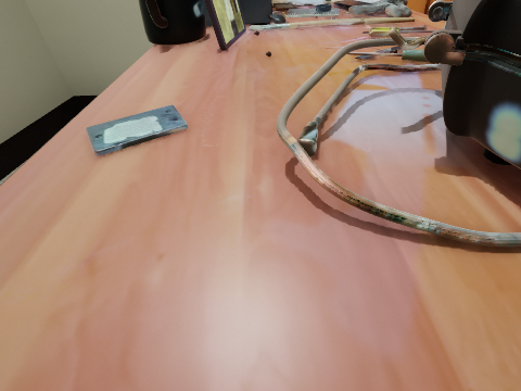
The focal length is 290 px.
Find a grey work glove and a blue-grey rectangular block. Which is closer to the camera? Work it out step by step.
Grey work glove: at (393, 5), depth ≈ 64.6 cm
Blue-grey rectangular block: at (118, 137), depth ≈ 25.5 cm
Depths: 25.5 < 64.6
Answer: blue-grey rectangular block
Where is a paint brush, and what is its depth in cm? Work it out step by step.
Location: (350, 20)
Opposite edges: (249, 27), (415, 18)
Span in the image = √((415 − 249)² + (27 − 18)²) = 166 px
Physical span ≈ 34.1 cm
Depth = focal length × physical span / span in the image = 290 × 34.1 / 166 = 59.6 cm
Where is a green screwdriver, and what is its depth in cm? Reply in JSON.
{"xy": [417, 53], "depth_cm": 38.7}
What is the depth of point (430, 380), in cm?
10.8
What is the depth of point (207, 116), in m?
0.292
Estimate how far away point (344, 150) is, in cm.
23.2
